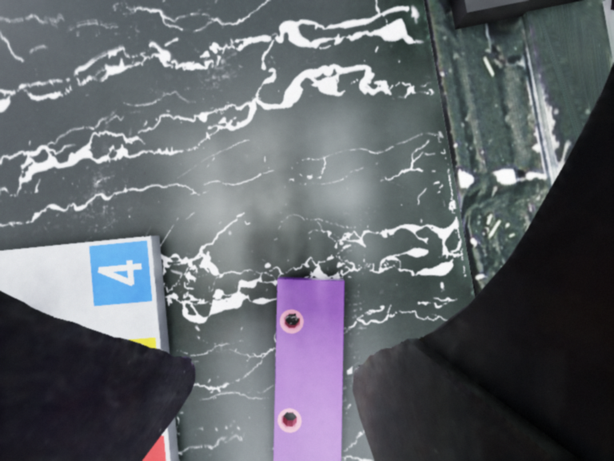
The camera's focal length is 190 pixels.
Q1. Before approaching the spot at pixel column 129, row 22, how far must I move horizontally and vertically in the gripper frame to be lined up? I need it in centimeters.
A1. Left 12.5 cm / up 21.5 cm.

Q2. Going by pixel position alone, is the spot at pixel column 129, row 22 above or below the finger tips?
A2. Above.

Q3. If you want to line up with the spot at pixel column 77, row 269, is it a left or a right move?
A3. Left.

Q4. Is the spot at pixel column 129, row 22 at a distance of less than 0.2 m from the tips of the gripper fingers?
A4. No.

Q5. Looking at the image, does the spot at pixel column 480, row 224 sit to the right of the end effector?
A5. Yes.

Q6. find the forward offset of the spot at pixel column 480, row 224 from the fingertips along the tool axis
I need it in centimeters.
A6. 6.2 cm.

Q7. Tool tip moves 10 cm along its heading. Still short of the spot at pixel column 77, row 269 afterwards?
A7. No.

